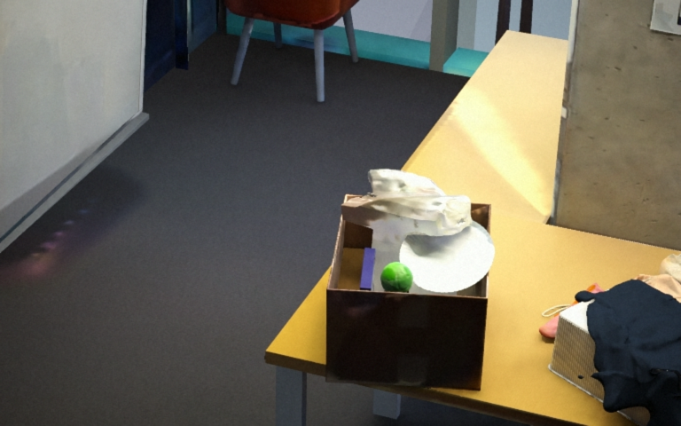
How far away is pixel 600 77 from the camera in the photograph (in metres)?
4.87

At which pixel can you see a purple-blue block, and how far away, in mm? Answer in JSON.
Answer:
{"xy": [365, 274], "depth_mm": 4334}

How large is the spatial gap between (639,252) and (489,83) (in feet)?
3.73

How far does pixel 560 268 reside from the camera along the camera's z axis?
490.9 centimetres

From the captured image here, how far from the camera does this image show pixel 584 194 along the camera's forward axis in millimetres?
5042

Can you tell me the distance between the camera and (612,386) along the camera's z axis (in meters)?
4.22

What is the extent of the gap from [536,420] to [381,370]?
38.8cm

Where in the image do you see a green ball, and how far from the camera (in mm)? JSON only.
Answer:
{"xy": [399, 276], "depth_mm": 4294}

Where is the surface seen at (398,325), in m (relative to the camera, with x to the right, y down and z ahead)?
(0.138, 0.266, 4.305)

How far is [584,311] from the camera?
4.42m

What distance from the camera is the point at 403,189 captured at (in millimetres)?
4602

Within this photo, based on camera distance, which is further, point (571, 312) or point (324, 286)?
point (324, 286)

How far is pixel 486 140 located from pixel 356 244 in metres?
0.98

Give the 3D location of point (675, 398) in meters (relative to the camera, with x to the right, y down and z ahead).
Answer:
(0.770, 0.425, 4.184)

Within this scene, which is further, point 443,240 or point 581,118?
point 581,118

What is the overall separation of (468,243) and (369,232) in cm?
39.3

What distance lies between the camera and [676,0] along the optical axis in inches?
184.70

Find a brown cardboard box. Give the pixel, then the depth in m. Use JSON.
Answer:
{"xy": [371, 351], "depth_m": 4.348}

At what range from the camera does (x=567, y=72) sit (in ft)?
16.11

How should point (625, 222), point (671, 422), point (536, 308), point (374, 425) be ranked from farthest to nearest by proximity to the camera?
point (374, 425) → point (625, 222) → point (536, 308) → point (671, 422)
